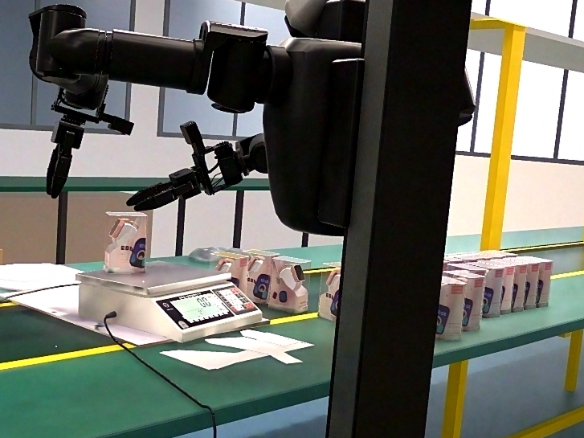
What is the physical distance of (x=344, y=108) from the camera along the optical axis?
1.439m

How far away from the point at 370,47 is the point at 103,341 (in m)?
0.830

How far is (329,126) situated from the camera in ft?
4.850

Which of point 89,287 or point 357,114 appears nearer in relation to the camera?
point 357,114

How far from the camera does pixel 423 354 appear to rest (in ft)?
4.795

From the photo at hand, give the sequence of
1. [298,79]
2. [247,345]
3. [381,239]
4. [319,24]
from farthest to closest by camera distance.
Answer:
[247,345] → [319,24] → [298,79] → [381,239]

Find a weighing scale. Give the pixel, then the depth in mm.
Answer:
[162, 272], 1939 mm

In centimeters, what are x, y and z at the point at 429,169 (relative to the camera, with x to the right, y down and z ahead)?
(22.2, -8.0, 141.6)

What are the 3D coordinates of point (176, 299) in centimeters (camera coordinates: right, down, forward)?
(-24.5, 17.1, 180.0)

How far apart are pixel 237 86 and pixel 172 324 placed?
53.3cm

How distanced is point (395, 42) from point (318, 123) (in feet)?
0.671

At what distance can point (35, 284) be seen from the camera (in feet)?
7.094

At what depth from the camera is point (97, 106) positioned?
5.567 feet

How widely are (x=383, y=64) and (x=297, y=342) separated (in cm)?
68.8

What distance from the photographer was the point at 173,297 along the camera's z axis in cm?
179.9

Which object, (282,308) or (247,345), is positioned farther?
(282,308)

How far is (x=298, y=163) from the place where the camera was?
1.506 metres

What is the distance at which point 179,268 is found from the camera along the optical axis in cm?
201.8

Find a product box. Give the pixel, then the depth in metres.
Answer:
(531, 284), 2.428 metres
